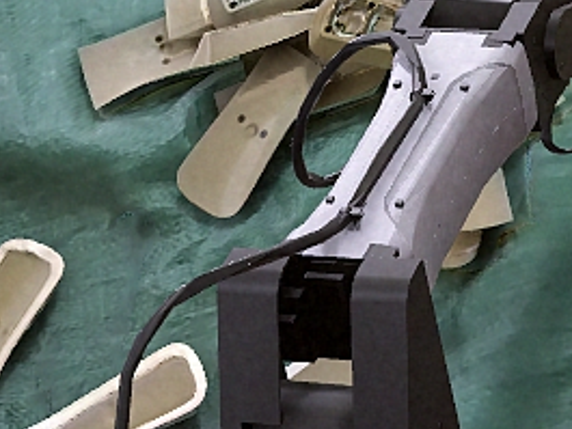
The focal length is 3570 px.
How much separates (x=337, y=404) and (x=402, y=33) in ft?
0.724

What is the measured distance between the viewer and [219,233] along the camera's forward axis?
2.133 metres

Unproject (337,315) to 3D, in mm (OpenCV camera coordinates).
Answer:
(23, 45, 1591)

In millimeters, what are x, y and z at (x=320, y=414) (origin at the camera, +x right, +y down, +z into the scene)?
(15, 88, 1577)

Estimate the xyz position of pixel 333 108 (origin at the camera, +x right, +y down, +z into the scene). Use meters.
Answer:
(0.029, -0.064, 2.157)

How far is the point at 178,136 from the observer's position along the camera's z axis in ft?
7.106

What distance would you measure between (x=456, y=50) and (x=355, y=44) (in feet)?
0.219

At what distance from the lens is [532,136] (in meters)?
2.092

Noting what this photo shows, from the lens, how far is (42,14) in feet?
7.350

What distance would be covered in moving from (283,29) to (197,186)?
0.354 feet

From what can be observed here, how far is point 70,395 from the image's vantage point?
83.72 inches

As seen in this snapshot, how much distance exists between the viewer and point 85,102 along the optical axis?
2.204 meters

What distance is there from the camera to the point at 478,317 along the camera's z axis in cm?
205.2

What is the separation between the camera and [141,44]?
2.198 metres

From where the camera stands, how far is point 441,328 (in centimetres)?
206.3
